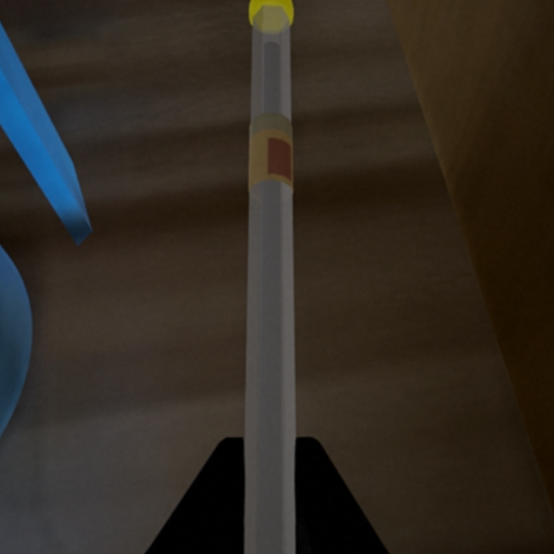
Straight-line distance, the pen located at (267, 398) to point (237, 541): 26 mm.
Seen from the camera, point (0, 356) lies at a depth of 132 mm.
The scene depth at the pen located at (267, 398) is 108 mm.
From the viewpoint of this photo, point (12, 331) is 138 mm away.
Relative to the camera, point (8, 364) sits at a depth of 136 mm.
Compared with point (237, 541), point (289, 13) is farther from the lens by 62 mm.
